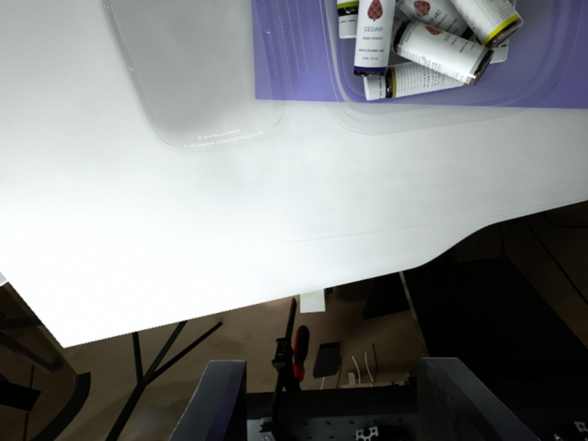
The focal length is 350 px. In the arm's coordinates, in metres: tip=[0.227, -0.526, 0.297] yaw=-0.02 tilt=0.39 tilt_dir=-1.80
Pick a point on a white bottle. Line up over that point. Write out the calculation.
White bottle: at (382, 18)
Going straight down, the gripper lands at: (329, 132)
Gap right in the picture ≈ 0.030 m
Gap up in the picture ≈ 0.084 m
Picture right, in the arm's axes = (cos(yaw), sin(yaw)) = (cos(-0.02), sin(-0.02)) = (1.000, -0.020)
Picture up, in the arm's axes = (-sin(yaw), cos(yaw)) = (0.020, 1.000)
Move = gap right × picture right + gap up × picture up = 0.030 × (1.000, -0.020) + 0.084 × (0.020, 1.000) = (0.032, 0.083) m
New position = tip + move = (0.227, -0.526) + (0.032, 0.083) = (0.259, -0.443) m
Length of the move = √(0.032² + 0.083²) = 0.089 m
Lined up to begin with (within 0.02 m)? 0.089 ≥ 0.02, so no
